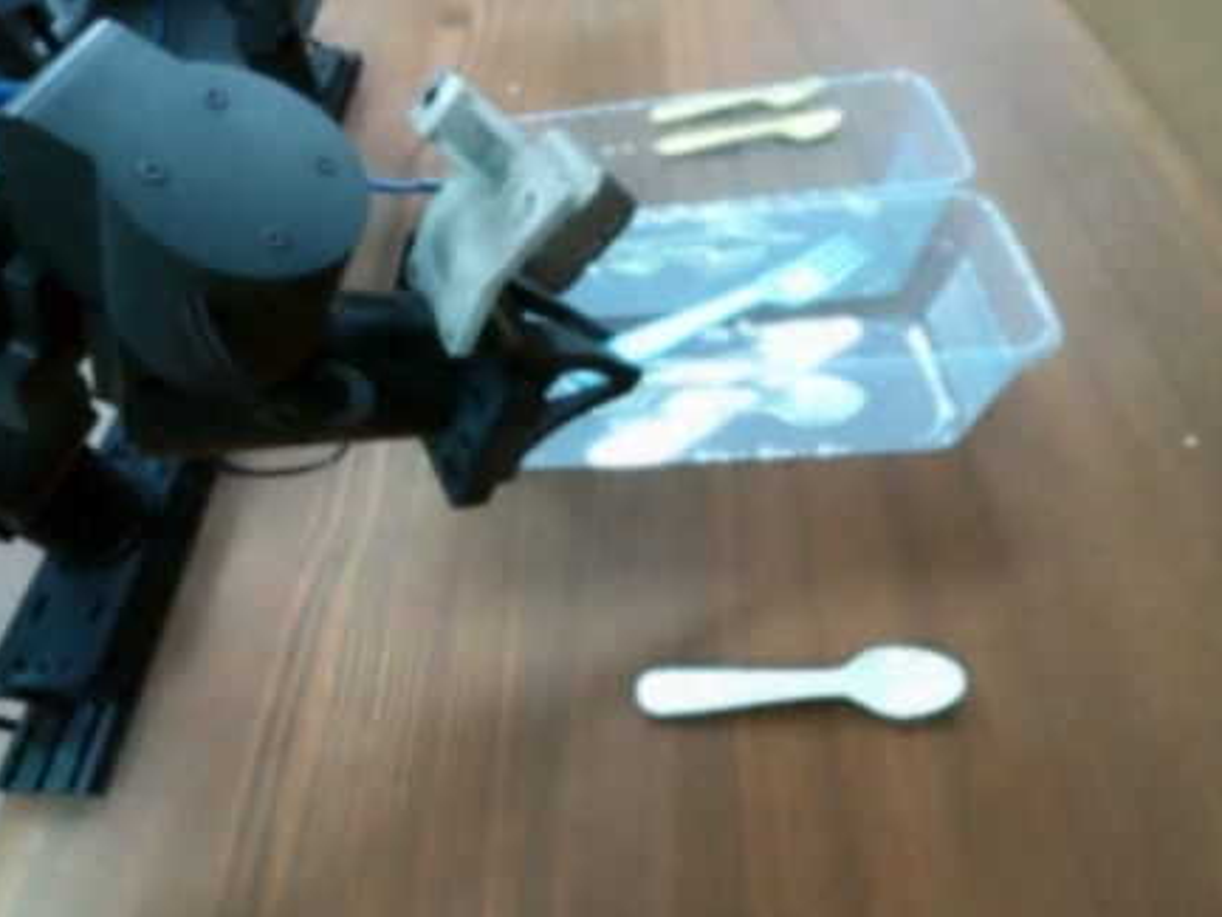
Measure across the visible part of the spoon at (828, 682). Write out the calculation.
Real span ≈ 15.8 cm
Edge pixels: (641, 682), (962, 682)
Apparent span = 962 - 641 = 321 px
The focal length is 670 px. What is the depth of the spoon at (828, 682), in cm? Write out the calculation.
Depth = focal length * real span / apparent span = 670 * 15.8 / 321 = 33.0 cm
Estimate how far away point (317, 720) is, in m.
0.384
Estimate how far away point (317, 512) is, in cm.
46.3
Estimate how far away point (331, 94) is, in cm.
71.1
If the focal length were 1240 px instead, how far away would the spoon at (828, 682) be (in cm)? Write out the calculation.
Depth = focal length * real span / apparent span = 1240 * 15.8 / 321 = 61.0 cm
